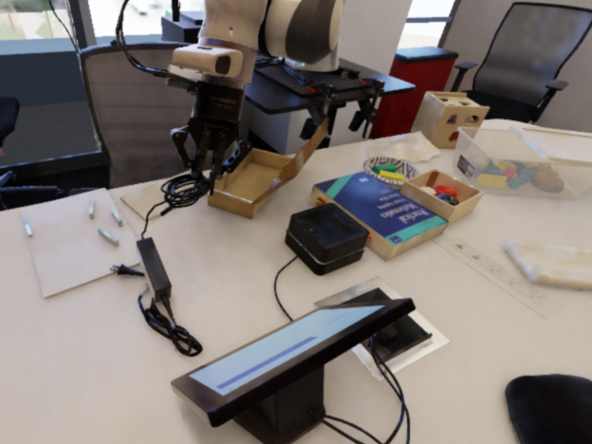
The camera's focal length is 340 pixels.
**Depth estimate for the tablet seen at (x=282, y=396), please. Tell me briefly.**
Around 39.6cm.

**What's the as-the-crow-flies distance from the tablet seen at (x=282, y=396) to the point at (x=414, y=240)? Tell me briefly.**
Approximately 48.9cm.

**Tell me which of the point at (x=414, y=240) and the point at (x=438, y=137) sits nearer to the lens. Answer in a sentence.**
The point at (x=414, y=240) is closer.

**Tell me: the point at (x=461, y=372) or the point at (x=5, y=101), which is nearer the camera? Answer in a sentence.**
That's the point at (x=461, y=372).

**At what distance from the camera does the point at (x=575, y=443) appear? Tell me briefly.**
Roughly 48.1cm from the viewpoint.

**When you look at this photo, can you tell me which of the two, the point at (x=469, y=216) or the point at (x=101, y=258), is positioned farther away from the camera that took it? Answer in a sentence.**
The point at (x=469, y=216) is further away.

